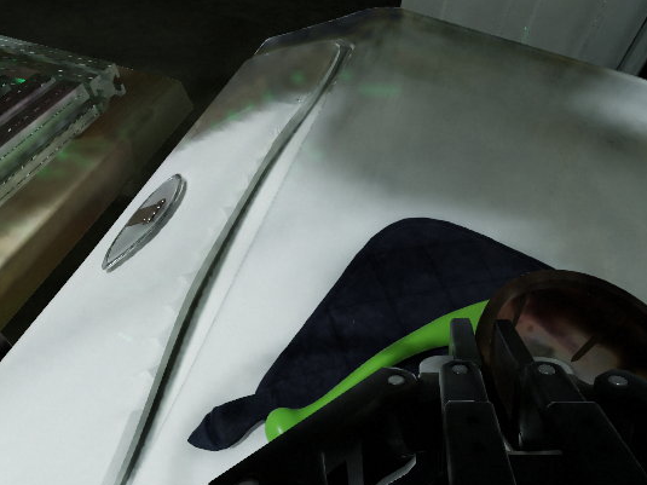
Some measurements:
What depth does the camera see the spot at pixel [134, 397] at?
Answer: 233 mm
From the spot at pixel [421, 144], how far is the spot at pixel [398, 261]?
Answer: 129 mm
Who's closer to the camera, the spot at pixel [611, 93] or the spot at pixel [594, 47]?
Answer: the spot at pixel [611, 93]
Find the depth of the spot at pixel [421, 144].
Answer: 342 mm
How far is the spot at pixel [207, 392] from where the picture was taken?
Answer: 213 mm
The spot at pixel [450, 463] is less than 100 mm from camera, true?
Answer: yes
